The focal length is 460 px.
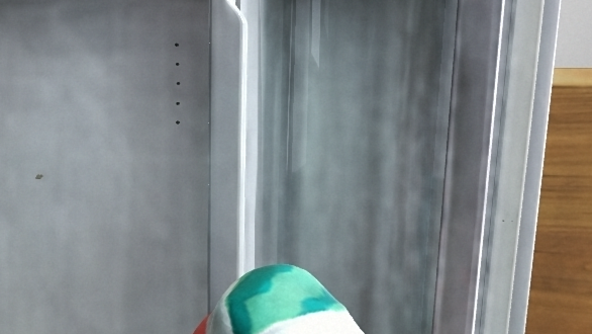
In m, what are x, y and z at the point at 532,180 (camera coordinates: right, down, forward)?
(0.149, 0.010, 0.295)

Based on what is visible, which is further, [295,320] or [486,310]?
[486,310]

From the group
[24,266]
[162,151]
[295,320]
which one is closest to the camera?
[295,320]

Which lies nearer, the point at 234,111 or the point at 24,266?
the point at 234,111

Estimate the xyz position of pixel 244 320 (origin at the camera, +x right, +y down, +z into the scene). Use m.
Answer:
(-0.009, 0.027, 0.080)

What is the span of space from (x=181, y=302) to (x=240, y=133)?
0.181 meters

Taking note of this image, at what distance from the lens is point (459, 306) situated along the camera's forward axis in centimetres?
19.3

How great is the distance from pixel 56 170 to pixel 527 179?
1.070 ft

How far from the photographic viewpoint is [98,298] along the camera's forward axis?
1.104 ft

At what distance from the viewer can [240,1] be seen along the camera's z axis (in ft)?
0.681

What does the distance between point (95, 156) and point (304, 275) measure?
10.86 inches

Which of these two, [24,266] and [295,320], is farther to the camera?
[24,266]

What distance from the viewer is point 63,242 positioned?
339mm

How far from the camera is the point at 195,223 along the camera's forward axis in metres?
0.322

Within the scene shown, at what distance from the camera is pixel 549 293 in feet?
1.378

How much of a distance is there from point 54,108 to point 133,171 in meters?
0.075

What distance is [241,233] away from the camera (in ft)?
0.656

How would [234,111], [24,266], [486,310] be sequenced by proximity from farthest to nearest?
[24,266] → [486,310] → [234,111]

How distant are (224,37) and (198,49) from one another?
127mm

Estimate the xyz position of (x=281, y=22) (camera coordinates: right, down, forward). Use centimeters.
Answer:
(-0.9, -8.5, 28.6)

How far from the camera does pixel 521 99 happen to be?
0.906 feet

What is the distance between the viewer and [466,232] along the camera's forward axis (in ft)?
0.628

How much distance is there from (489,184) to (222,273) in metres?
0.175
